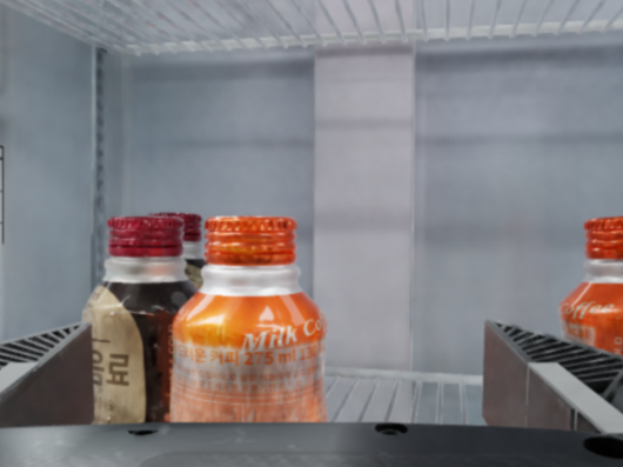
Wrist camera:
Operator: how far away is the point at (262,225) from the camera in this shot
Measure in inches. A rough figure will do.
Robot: 10
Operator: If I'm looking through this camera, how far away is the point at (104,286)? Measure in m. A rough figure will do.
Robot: 0.33
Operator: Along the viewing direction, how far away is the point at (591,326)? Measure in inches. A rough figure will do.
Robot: 12
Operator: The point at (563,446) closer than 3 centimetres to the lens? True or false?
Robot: False.
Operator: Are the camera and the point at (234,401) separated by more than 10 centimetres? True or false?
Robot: True.
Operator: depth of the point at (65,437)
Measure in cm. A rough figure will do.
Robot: 7
